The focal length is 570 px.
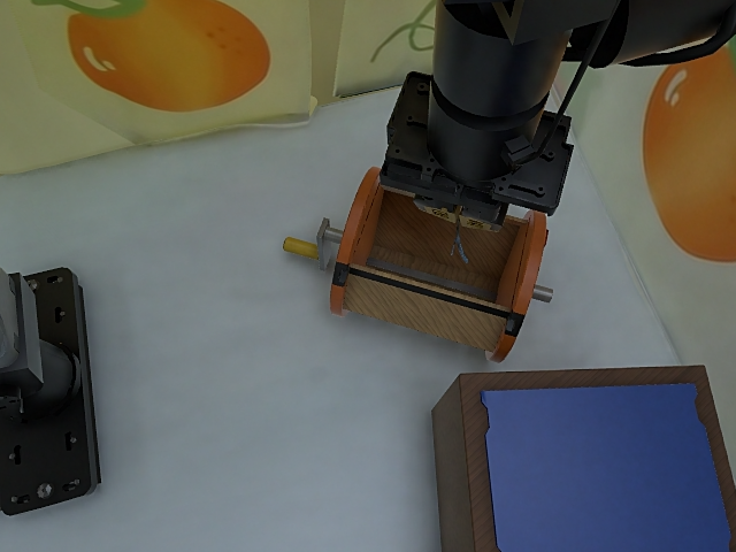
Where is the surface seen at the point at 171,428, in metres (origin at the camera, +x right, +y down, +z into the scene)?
(-0.170, 0.132, 0.491)

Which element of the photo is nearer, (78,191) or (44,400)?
(44,400)

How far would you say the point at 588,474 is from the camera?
1.059 ft

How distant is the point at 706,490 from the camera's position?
1.049ft

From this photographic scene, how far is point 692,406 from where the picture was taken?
0.336 meters

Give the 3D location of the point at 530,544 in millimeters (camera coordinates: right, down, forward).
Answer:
(89, 147, 310)

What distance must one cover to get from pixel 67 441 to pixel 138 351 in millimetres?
92

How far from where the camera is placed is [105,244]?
1.815ft

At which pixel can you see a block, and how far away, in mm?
[452, 470], 383 mm

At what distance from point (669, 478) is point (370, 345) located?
0.866 feet

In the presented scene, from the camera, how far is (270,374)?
0.508 meters

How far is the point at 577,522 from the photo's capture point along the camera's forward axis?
31.4 centimetres

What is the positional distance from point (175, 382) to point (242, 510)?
0.125 m

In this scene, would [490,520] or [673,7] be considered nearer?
[673,7]

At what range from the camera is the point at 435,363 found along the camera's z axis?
1.677ft

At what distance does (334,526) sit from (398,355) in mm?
152

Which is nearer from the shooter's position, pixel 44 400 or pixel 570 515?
pixel 570 515

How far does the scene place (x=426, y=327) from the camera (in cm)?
44.5
